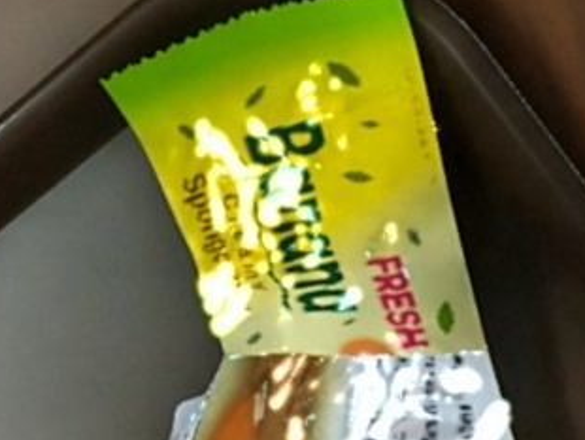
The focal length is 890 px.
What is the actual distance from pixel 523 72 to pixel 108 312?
101mm

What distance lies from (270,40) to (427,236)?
0.047 m

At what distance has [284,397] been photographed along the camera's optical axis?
0.602 feet

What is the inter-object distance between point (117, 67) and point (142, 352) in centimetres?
6.4

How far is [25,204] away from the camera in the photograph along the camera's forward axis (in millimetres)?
190

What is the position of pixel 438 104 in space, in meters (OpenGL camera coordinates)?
(0.029, 0.023, -0.174)

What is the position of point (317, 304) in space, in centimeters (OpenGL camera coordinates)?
(0.5, -1.6, -17.3)

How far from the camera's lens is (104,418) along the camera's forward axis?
20.1cm

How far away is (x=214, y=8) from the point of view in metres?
0.166

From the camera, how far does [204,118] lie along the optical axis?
0.168 meters

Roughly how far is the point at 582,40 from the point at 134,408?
0.405 feet

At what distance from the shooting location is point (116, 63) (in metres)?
0.167

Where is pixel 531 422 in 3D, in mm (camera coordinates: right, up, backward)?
(52, -44, -192)

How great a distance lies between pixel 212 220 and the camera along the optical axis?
0.174 metres

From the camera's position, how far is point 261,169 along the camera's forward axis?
16.9cm

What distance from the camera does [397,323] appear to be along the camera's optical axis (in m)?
0.172
